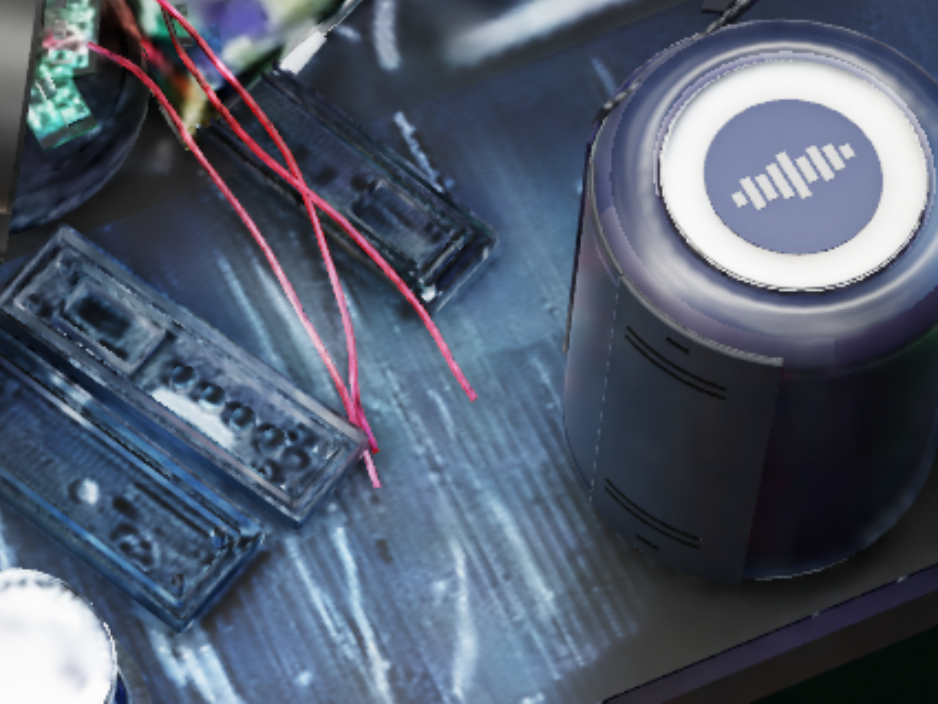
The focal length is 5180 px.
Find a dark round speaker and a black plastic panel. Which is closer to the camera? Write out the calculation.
Dark round speaker: at (749, 327), depth: about 139.1 cm
Black plastic panel: at (96, 334), depth: about 155.6 cm
Depths: 139.1 < 155.6
Closer to the camera: dark round speaker
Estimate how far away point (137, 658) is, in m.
1.509
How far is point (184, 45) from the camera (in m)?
1.598
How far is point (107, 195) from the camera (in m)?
1.586
